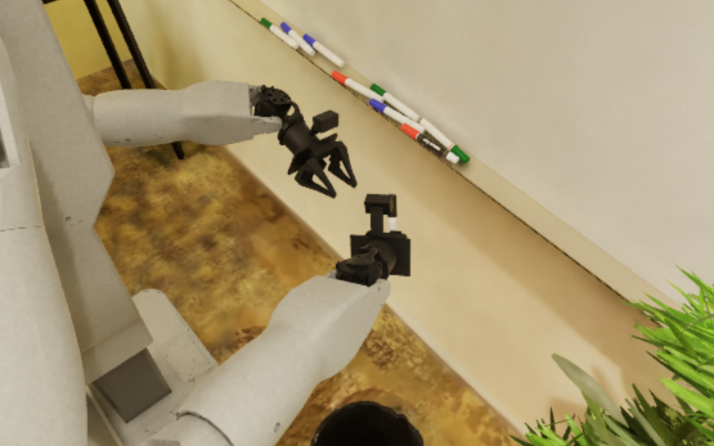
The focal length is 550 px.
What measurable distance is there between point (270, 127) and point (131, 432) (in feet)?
2.634

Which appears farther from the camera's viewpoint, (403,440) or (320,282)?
(403,440)

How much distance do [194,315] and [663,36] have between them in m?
1.482

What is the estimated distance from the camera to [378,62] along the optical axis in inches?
45.61

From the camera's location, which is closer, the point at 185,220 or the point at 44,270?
the point at 44,270

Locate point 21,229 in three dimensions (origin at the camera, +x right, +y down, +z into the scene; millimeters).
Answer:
(-262, 5, 425)

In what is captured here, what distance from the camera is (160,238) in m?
1.926

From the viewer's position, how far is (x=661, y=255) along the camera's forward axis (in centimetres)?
85.8

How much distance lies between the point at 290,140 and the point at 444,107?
0.310 metres

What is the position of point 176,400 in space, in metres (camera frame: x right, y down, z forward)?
(-0.440, 0.434, 1.329)

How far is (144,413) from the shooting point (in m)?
1.306

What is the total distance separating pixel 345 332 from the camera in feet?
2.267

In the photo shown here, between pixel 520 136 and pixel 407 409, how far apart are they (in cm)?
94.0

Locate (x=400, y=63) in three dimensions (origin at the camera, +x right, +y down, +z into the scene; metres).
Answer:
(0.088, -0.322, 1.107)

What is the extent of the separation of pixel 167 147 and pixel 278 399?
6.033ft

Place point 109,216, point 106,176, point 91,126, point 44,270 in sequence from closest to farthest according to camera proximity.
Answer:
point 44,270, point 91,126, point 106,176, point 109,216

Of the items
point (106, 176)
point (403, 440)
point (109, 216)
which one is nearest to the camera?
point (106, 176)

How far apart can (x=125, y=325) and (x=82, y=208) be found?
0.326 metres

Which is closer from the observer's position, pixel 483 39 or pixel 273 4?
pixel 483 39

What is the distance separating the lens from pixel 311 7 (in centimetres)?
124.4

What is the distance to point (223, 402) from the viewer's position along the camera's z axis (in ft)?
1.808

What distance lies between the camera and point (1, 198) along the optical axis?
0.414 metres

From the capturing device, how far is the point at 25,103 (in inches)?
24.92
